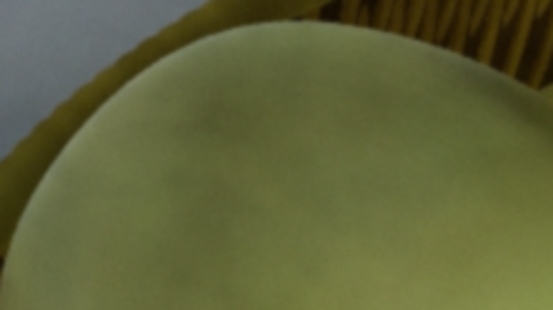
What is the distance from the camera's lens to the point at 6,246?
0.537 feet

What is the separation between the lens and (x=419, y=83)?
0.466 ft

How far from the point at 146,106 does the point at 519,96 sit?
0.04 meters

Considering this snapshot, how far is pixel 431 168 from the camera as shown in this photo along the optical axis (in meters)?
0.13

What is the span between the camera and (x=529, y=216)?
0.13 meters

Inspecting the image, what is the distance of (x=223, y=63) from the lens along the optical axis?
147 millimetres

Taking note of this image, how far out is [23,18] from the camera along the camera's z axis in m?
0.27

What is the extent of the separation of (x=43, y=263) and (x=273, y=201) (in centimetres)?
2.8

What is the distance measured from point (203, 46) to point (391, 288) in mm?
42

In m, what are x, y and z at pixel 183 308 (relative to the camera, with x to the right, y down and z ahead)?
(-0.009, 0.015, 0.130)

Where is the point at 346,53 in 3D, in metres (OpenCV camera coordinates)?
(0.007, -0.011, 0.147)

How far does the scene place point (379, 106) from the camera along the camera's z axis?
13.8 centimetres

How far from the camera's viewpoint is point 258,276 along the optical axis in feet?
0.42

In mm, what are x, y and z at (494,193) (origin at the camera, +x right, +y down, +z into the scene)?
(21, 4, 132)

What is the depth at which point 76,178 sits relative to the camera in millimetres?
146
